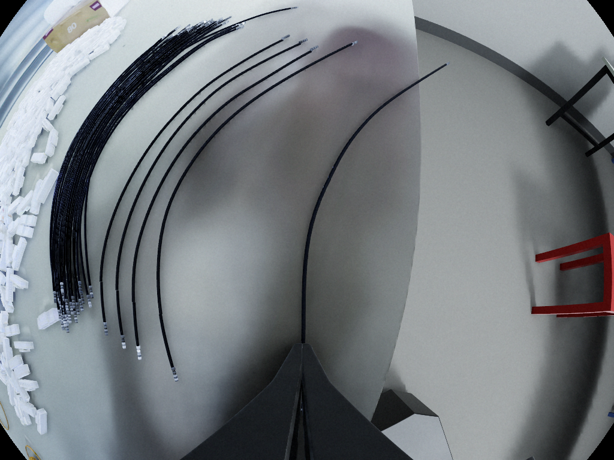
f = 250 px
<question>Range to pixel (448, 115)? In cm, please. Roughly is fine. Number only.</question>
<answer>104</answer>
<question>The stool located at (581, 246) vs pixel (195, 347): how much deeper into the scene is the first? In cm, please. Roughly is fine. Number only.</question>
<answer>47</answer>
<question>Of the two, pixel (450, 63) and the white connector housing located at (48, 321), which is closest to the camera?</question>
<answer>white connector housing located at (48, 321)</answer>
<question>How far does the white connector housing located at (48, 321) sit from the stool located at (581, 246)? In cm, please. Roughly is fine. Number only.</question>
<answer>137</answer>
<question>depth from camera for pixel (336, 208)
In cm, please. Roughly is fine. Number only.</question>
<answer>12</answer>
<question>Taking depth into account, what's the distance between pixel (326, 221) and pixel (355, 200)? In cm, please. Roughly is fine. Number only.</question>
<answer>2</answer>
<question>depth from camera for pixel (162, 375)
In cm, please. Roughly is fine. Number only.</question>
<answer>10</answer>
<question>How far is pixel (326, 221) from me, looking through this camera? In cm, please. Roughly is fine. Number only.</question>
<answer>12</answer>
